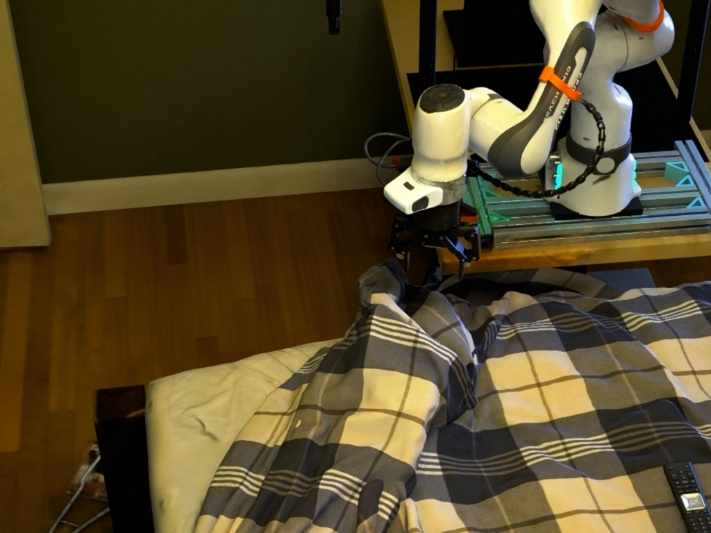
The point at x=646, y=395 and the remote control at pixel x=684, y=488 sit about 0.23m from each other.
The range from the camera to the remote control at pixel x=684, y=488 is 2.27m.
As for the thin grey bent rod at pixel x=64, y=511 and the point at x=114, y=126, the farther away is the point at x=114, y=126.
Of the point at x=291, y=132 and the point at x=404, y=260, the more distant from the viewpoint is the point at x=291, y=132.
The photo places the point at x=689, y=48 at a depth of 2.89m.
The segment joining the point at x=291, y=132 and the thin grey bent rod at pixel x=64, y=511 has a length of 1.34m.
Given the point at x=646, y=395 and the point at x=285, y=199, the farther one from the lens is the point at x=285, y=199.
